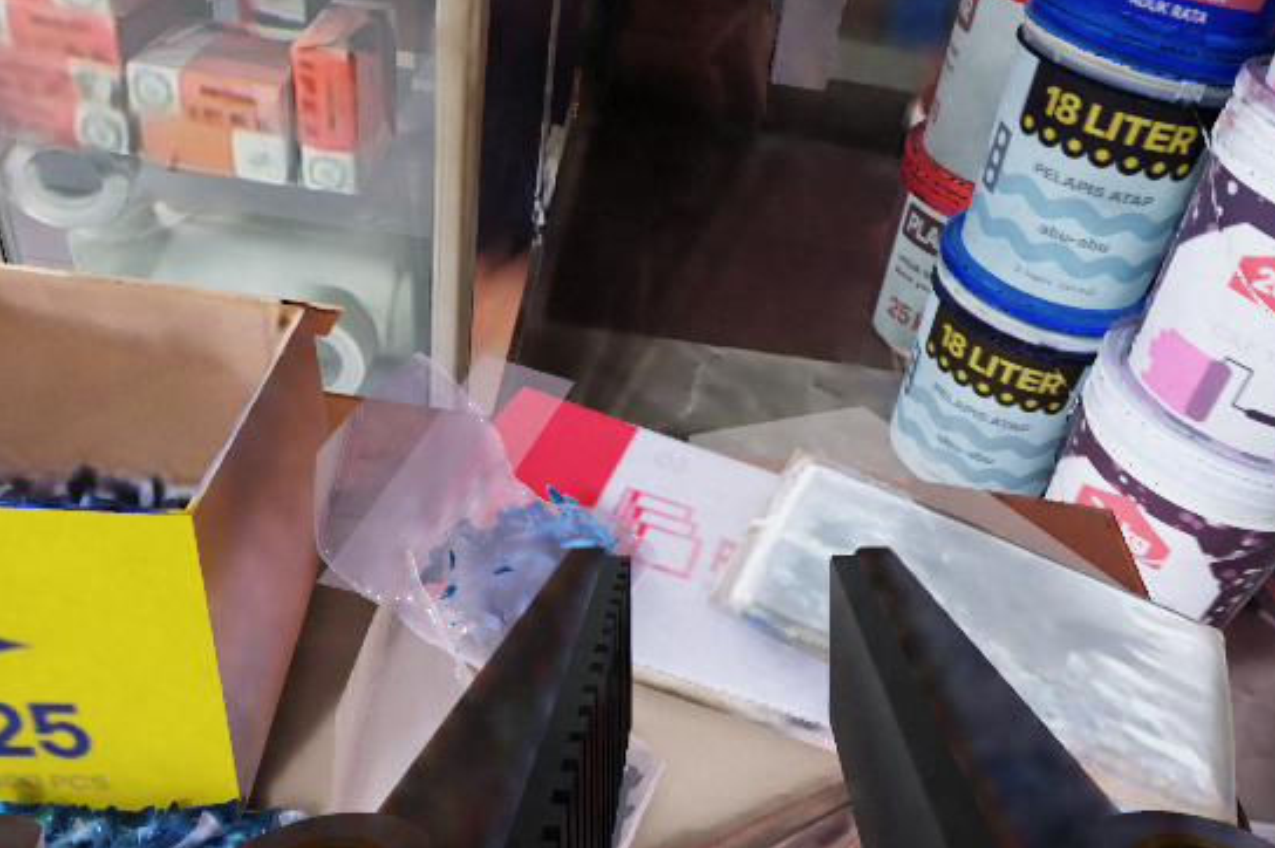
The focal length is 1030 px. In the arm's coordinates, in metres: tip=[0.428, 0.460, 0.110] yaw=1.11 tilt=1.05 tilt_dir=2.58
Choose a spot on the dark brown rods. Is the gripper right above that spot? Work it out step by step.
Dark brown rods: pixel (819, 842)
Going straight down, the gripper lands: below the picture
Offset right in the picture ~ 0.057 m
Offset up in the picture ~ 0.073 m
Picture right, in the arm's axes = (cos(yaw), sin(yaw)) = (cos(1.11), sin(1.11)) = (0.445, 0.896)
Picture up, in the arm's axes = (-sin(yaw), cos(yaw)) = (-0.896, 0.445)
Move = offset right * picture right + offset up * picture up = 0.057 * (0.445, 0.896) + 0.073 * (-0.896, 0.445) = (-0.040, 0.084) m
Target = tip + move = (0.428, 0.460) + (-0.040, 0.084) = (0.388, 0.544) m
Length of the move = sqrt((-0.040)**2 + 0.084**2) = 0.093 m
Lined up (within 0.02 m)? 0.093 >= 0.02, so no
